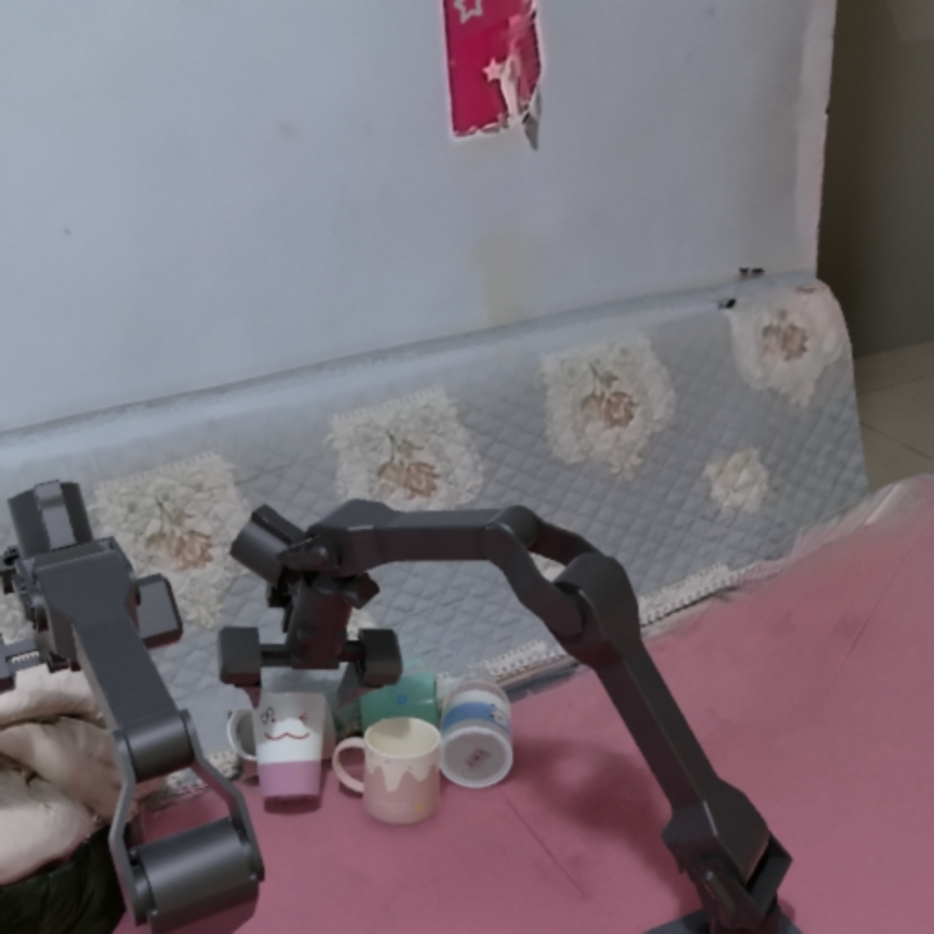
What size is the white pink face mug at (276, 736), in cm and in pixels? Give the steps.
Actual span ≈ 11.3 cm
Edges: (276, 693), (276, 800)
Span in the image = 800 − 693 = 107 px
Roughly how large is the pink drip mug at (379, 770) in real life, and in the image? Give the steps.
Actual span ≈ 11.9 cm
Edges: (333, 769), (439, 772)
Span in the image = √((439 − 333)² + (772 − 769)²) = 106 px
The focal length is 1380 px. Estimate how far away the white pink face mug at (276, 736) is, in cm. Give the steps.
Depth = focal length × actual span / span in the image = 1380 × 11.3 / 107 = 145.7 cm
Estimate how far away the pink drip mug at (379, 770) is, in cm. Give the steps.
Depth = focal length × actual span / span in the image = 1380 × 11.9 / 106 = 154.9 cm
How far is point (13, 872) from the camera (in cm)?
126.1
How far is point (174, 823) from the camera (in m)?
1.50
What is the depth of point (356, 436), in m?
1.68
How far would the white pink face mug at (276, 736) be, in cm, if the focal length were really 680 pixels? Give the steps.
Depth = focal length × actual span / span in the image = 680 × 11.3 / 107 = 71.8 cm
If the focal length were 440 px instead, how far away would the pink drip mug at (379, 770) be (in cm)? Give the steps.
Depth = focal length × actual span / span in the image = 440 × 11.9 / 106 = 49.4 cm
